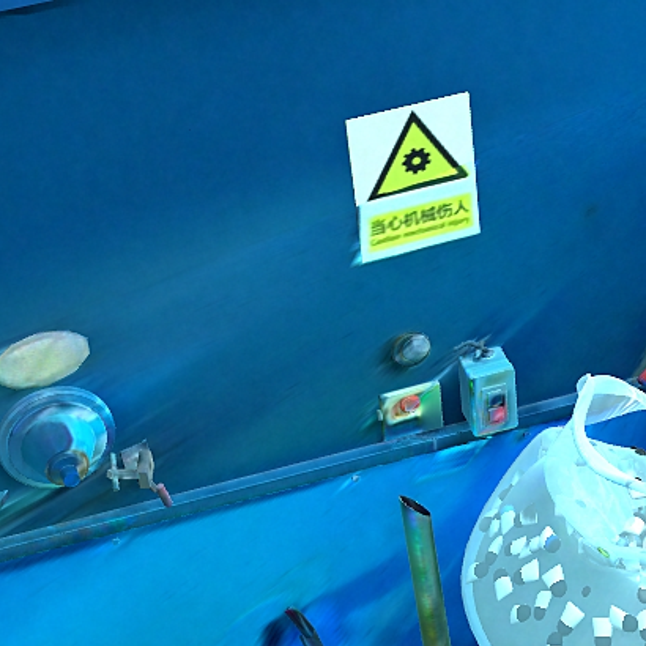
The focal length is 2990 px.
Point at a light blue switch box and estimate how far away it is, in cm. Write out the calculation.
Pixel: (484, 377)
Edge pixels: (481, 340), (493, 433)
Size in pixels = sqrt((493 - 481)^2 + (433 - 340)^2) = 94 px
True size ≈ 12.1 cm
Depth = focal length * true size / size in pixels = 2990 * 12.1 / 94 = 384.9 cm
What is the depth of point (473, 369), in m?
3.781
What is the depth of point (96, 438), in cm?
365.5
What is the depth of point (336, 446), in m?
3.820
